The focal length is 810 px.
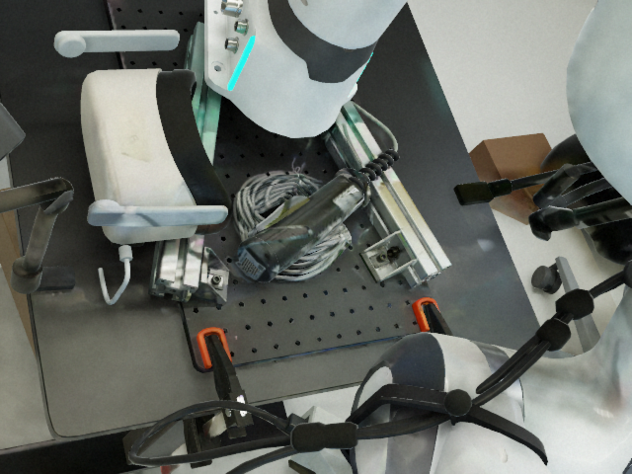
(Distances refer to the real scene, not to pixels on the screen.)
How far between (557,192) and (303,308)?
35.6cm

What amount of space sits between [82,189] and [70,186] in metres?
0.232

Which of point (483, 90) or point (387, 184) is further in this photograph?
point (483, 90)

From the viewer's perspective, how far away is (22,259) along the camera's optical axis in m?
0.717

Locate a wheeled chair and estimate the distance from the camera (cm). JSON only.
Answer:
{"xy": [549, 278], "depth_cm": 203.7}

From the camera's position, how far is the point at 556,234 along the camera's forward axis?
221.4cm

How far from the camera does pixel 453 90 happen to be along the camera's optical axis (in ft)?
7.594

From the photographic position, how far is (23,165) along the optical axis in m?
0.814

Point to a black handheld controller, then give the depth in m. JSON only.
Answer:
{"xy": [270, 250], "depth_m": 0.819}

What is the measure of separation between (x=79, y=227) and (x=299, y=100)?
0.260 meters

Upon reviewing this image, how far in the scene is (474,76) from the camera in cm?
238.5

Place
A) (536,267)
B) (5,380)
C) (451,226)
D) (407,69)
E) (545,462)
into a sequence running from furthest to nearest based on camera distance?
(536,267), (5,380), (407,69), (451,226), (545,462)

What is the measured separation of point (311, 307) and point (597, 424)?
44.0cm

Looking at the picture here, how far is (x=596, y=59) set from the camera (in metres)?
0.352

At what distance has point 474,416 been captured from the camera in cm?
41.9

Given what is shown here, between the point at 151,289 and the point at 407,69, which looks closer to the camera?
the point at 151,289

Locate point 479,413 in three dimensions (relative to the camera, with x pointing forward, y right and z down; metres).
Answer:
(0.421, 0.085, 0.092)

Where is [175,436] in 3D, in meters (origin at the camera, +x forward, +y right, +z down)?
(1.281, -0.222, 0.316)

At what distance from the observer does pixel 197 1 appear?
0.998 m
